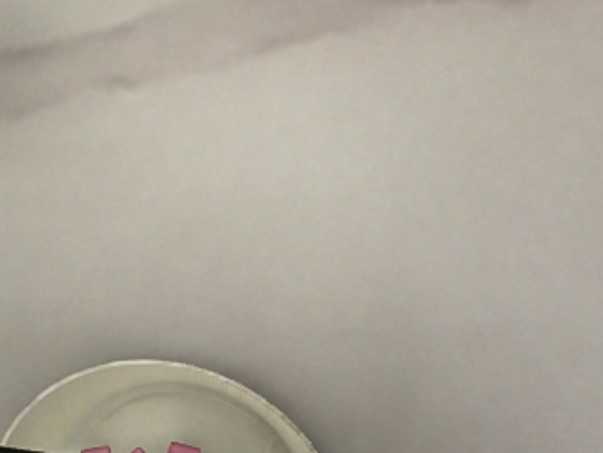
(1) distance camera pixel (324, 224)
In cm, please. Round it. Tell me briefly.
Solution: Somewhere near 28 cm.
(2) Quick one: depth of pixel (365, 301)? In cm, please. Round it. Tell me briefly.
Solution: 28 cm or so.
(3) What is the distance between the camera and pixel (96, 173)? In cm, please. Round it. Tell me briefly.
Solution: Maybe 28 cm.
(4) camera to pixel (427, 68) distance pls
In cm, please. Round it. Tell me briefly.
Solution: About 28 cm.
(5) What depth would a depth sensor at the camera report for pixel (61, 0)? In cm, please. Round it. Tell me briefly.
Solution: Estimated at 28 cm.
(6) how far is pixel (96, 173) from pixel (523, 8) in real life
In cm, please. Round it. Tell me briefly.
Solution: Best guess: 18 cm.
